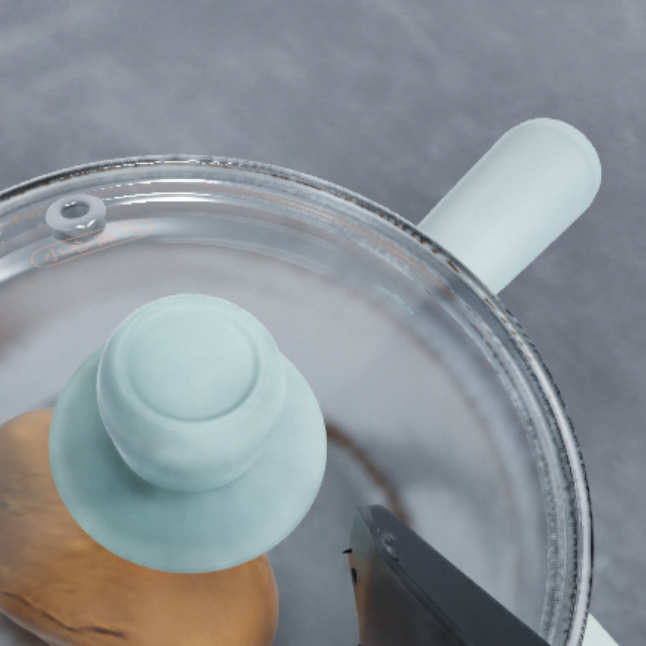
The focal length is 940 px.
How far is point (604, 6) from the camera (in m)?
0.477
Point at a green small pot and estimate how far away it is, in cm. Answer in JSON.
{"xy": [515, 173], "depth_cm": 25.4}
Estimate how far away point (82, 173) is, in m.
0.215
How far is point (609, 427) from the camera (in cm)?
35.7
